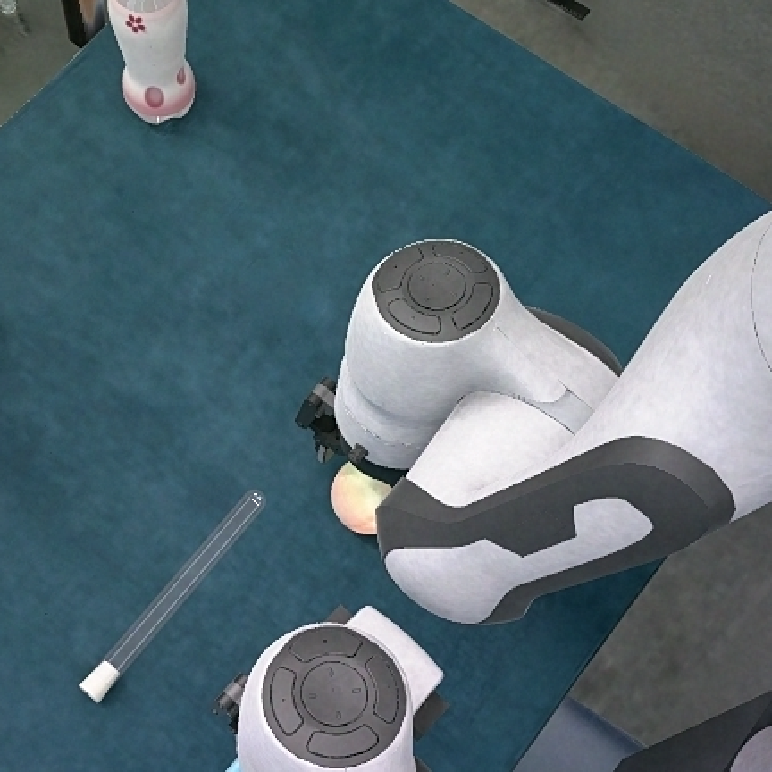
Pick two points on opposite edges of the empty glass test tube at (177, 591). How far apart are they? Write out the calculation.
Real span ~ 19.6 cm
Endpoints: (101, 679), (262, 493)
Span in pixels = sqrt((262 - 101)**2 + (679 - 493)**2) = 246 px
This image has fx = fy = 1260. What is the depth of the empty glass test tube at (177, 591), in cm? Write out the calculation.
Depth = focal length * real span / span in pixels = 1260 * 19.6 / 246 = 100.4 cm
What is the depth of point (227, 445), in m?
1.072
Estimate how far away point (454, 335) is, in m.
0.683
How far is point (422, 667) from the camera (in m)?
0.752
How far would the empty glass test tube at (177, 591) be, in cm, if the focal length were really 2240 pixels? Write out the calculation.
Depth = focal length * real span / span in pixels = 2240 * 19.6 / 246 = 178.5 cm
